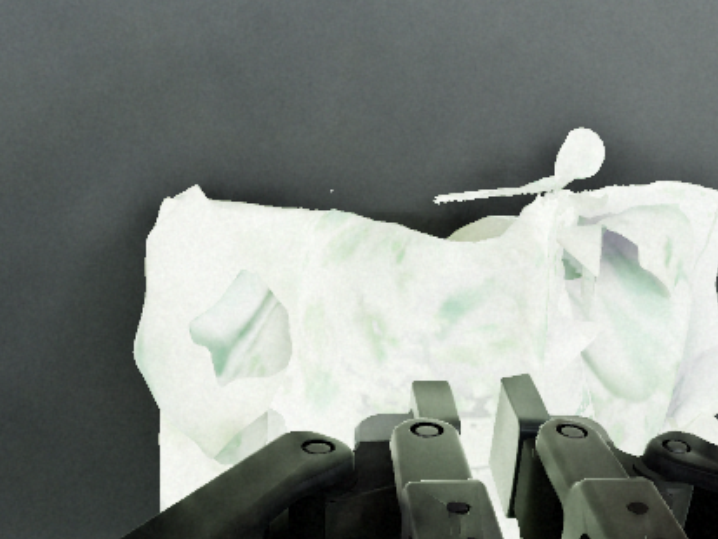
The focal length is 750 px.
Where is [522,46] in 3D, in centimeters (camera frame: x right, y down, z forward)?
(4.3, -6.0, 19.0)

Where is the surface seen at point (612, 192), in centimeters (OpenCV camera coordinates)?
(6.5, -2.1, 18.5)

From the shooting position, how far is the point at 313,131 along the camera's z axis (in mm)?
195

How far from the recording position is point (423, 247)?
0.140 meters

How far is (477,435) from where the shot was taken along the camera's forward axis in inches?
6.13

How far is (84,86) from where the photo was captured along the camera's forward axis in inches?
7.41

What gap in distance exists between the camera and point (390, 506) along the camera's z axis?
117mm

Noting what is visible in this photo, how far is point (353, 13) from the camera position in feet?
0.611

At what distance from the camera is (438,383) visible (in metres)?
0.148

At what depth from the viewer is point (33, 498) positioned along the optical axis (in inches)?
8.75

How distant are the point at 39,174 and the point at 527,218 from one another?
0.132 meters

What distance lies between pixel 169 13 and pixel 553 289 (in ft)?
0.399

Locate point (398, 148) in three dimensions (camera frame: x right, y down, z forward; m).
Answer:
(0.011, -0.032, 0.197)

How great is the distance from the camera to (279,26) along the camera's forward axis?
0.187 meters

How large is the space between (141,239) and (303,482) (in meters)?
0.114
